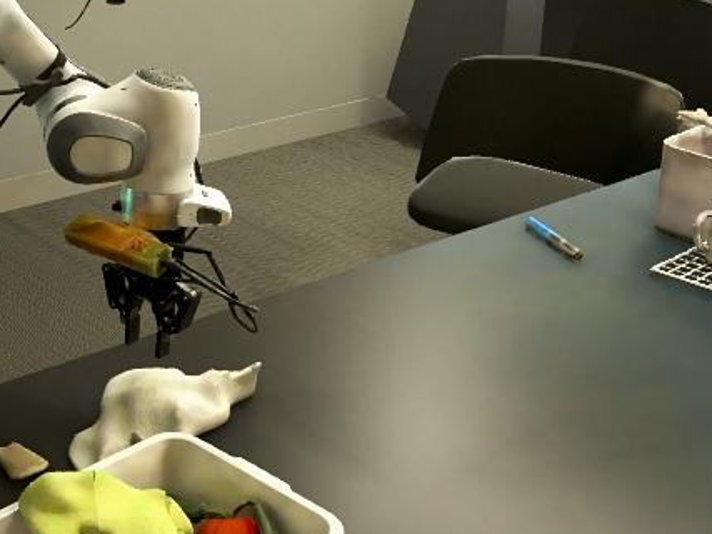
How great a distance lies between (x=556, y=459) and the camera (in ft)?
5.796

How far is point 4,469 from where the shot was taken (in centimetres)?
162.4

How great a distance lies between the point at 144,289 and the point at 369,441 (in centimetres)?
35.0

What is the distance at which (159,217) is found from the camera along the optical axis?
159.5 cm

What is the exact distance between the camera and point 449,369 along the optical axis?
77.08 inches

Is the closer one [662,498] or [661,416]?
[662,498]

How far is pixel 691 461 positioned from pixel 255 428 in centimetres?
55.9

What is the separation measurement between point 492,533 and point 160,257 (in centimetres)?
49.8

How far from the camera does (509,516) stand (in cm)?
164.1

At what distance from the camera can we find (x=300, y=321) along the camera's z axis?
2.052 m

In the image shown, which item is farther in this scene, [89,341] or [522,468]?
[89,341]

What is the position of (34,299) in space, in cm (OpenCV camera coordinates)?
(-85.8, 8.7, 361.8)

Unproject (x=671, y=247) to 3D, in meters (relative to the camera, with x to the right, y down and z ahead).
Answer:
(0.549, -0.034, 2.440)

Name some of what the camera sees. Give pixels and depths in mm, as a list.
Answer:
- yellow-green cloth (60, 501): 1355 mm

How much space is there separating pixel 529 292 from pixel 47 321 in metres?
1.687

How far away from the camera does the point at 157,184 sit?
157.9 cm

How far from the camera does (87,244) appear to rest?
1574 mm

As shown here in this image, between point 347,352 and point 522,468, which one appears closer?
point 522,468
